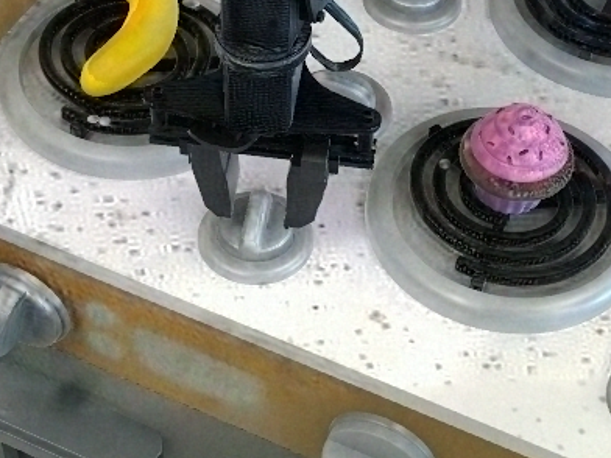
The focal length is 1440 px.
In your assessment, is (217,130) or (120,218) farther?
(120,218)

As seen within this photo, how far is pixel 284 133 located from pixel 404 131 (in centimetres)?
13.3

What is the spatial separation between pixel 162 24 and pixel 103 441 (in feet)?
0.72

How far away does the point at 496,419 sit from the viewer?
62.0 centimetres

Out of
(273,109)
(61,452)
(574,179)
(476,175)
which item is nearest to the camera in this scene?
(273,109)

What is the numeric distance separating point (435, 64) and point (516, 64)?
0.04 meters

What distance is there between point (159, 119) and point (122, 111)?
0.08 m

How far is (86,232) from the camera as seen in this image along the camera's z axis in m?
0.68

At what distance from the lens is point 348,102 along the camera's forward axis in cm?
61.9

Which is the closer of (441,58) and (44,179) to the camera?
(44,179)

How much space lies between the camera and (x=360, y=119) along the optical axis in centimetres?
61.3

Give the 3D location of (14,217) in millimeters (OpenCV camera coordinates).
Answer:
(-137, -6, 682)

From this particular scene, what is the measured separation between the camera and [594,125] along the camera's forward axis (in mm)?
737

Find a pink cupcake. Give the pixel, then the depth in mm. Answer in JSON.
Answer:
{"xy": [530, 172], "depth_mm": 640}

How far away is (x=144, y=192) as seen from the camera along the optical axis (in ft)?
2.28

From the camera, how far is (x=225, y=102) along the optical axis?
0.60 meters

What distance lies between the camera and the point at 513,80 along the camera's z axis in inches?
29.75

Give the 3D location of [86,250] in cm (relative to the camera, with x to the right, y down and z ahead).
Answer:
(-10.2, 1.0, 67.1)
